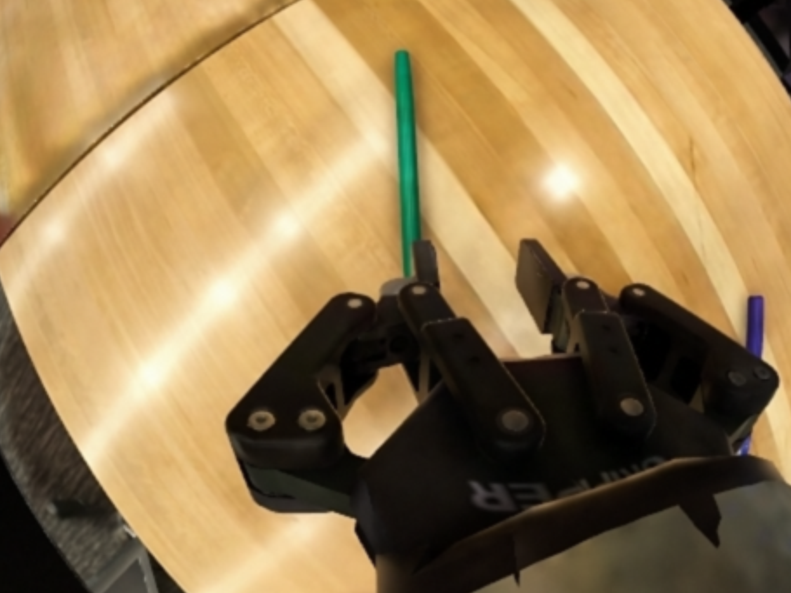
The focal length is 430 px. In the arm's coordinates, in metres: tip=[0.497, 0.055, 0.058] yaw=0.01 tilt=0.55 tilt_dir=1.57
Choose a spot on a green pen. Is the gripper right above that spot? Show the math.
Green pen: at (411, 197)
Spot straight below the gripper: (455, 267)
Error right in the picture ≈ -0.022 m
Error up in the picture ≈ 0.034 m
Picture right, in the arm's axes = (cos(yaw), sin(yaw)) = (cos(0.01), sin(0.01)) = (1.000, 0.010)
Picture up, in the arm's axes = (-sin(yaw), cos(yaw)) = (-0.010, 1.000)
Move = error right × picture right + error up × picture up = -0.022 × (1.000, 0.010) + 0.034 × (-0.010, 1.000) = (-0.022, 0.034) m
Target = tip + move = (0.497, 0.055) + (-0.022, 0.034) = (0.475, 0.089) m
Length of the move = √((-0.022)² + 0.034²) = 0.040 m
Lined up (within 0.02 m)? 0.040 ≥ 0.02, so no
